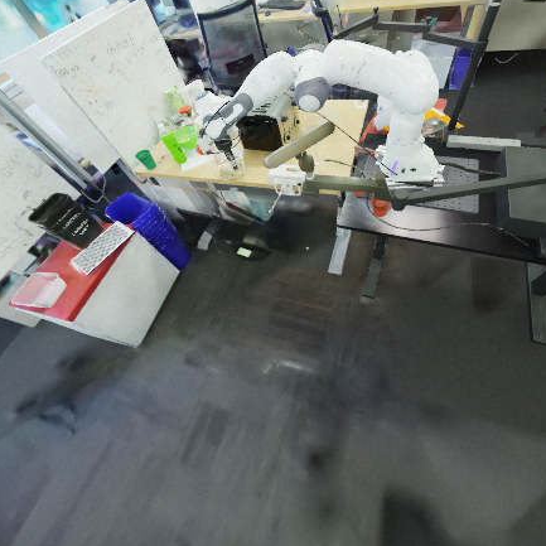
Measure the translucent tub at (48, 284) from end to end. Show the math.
Real span ≈ 19.1 cm
Endpoints: (29, 306), (54, 273)
Span in the image = √((54 - 29)² + (306 - 273)²) = 41 px
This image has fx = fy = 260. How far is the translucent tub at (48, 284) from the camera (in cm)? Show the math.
Distance = focal length × real span / span in the image = 260 × 19.1 / 41 = 121.1 cm
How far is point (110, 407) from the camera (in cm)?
149.4
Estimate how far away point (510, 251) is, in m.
0.896
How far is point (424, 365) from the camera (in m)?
1.384
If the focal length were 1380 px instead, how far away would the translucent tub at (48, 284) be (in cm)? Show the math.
Distance = focal length × real span / span in the image = 1380 × 19.1 / 41 = 642.9 cm
